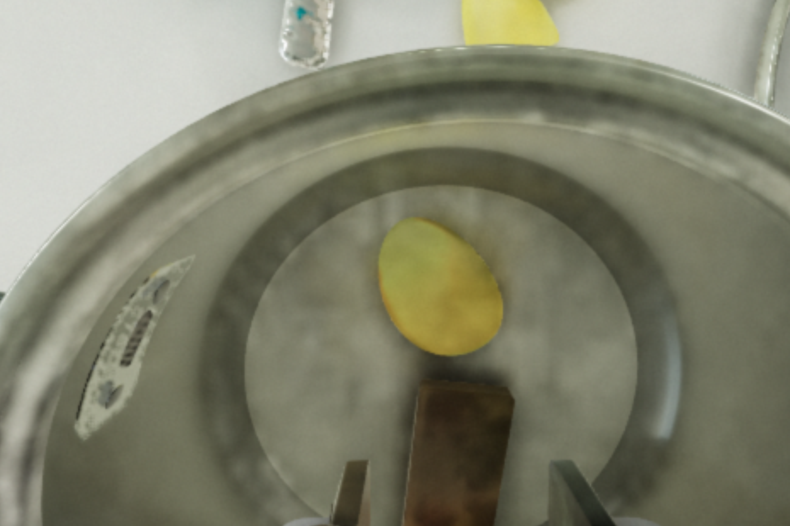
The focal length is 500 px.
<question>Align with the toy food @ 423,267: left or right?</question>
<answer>left</answer>
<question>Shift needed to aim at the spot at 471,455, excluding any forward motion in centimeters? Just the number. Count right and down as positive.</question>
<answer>(+0.6, -0.2)</answer>
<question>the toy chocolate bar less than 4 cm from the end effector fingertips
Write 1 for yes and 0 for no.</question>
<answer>1</answer>
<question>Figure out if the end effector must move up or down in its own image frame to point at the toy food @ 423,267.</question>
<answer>up</answer>
